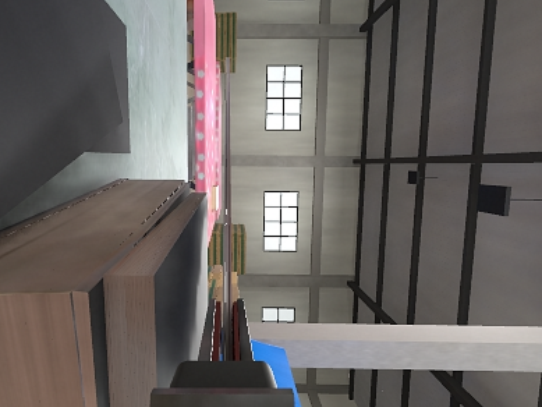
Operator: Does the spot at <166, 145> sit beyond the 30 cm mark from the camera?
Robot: yes
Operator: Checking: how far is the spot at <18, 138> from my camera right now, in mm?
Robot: around 180 mm
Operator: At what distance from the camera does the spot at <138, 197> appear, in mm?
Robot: around 347 mm
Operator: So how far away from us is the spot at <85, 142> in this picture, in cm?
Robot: around 27.7 cm
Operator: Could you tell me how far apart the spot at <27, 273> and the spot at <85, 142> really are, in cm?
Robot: around 18.7 cm
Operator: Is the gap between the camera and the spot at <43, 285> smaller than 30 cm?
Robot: yes
